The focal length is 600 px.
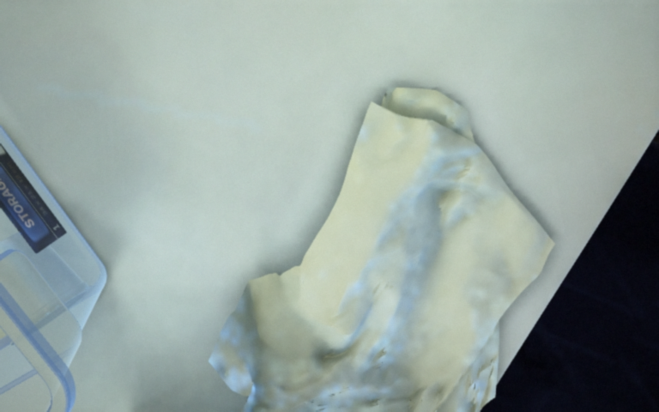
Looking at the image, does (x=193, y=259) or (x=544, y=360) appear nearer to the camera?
(x=193, y=259)

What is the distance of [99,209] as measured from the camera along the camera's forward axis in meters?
0.338

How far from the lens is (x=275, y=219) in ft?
1.097

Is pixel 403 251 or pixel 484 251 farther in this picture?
pixel 484 251

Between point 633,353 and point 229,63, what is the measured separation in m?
1.129

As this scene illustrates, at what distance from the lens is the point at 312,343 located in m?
0.320

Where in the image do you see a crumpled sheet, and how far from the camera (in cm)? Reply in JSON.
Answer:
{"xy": [415, 221], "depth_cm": 30.9}

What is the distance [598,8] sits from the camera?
296 mm

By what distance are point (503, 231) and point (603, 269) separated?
908 millimetres

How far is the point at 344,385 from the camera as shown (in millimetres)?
316

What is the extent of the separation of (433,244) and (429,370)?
0.244 feet

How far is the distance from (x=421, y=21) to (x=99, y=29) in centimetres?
16.5

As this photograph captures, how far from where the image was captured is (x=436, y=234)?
324mm

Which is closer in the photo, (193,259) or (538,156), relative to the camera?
(538,156)

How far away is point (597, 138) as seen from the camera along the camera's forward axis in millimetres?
313

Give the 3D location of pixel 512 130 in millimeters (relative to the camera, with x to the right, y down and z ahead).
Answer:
(96, -40, 314)

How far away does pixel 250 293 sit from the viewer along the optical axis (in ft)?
1.093

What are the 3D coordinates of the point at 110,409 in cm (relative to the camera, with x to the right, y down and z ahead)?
(-13.7, 12.7, 37.5)
